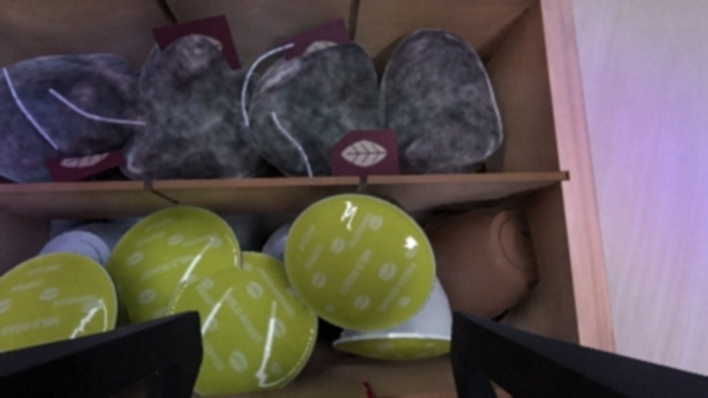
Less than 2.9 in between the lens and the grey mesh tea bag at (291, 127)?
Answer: No.
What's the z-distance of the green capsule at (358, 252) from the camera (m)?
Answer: Maybe 0.147 m.
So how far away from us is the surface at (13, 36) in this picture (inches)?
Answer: Approximately 7.0 in.
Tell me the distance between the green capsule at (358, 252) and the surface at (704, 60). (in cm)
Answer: roughly 24.0 cm
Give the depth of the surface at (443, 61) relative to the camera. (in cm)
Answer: Roughly 17.8 cm.
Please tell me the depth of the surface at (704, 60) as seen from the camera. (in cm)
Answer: Looks like 25.0 cm.
